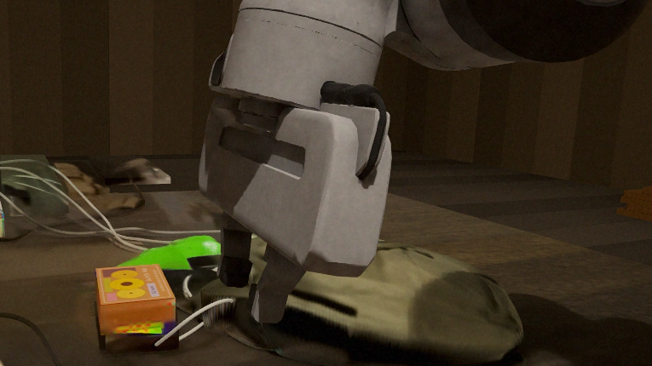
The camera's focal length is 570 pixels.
Operator: which one closer to camera, the orange box seen at (147, 300) or pixel (260, 166)?
Robot: Pixel (260, 166)
Operator: Does pixel (509, 42) sit beyond the 0.5 m mark from the camera? Yes or no?
Robot: No
Operator: How far apart are the orange box seen at (147, 300) and the dark cord seen at (8, 315) in real space, point to point?
Robot: 0.172 m
Operator: Is pixel (631, 196) at a shallower depth than the dark cord seen at (8, 315)? Yes or no?
Robot: No
Operator: Depth reading at pixel (426, 292)?
Robot: 0.774 m
Operator: Would you say pixel (494, 308) sits under 1.9 m away from the camera? Yes or no?
Robot: Yes
